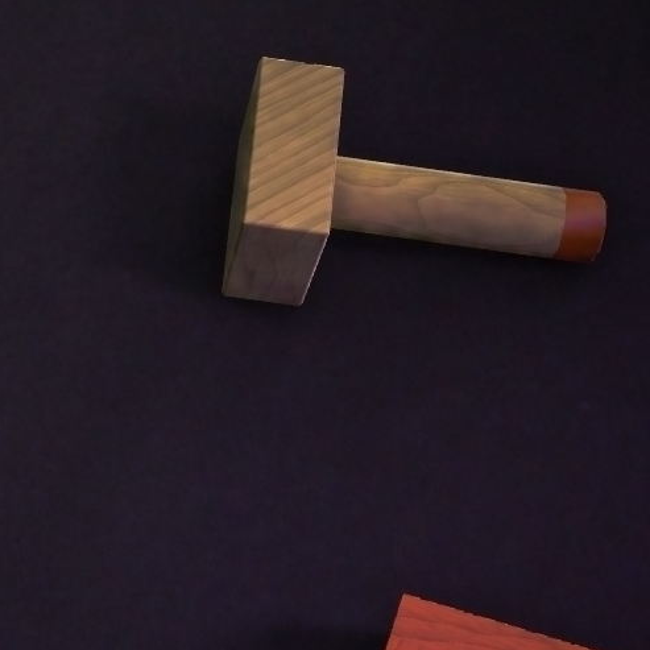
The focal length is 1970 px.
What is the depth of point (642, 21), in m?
0.598
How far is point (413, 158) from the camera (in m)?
0.592
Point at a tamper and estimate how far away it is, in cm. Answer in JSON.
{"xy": [292, 206], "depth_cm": 53.2}
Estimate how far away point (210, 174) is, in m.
0.599
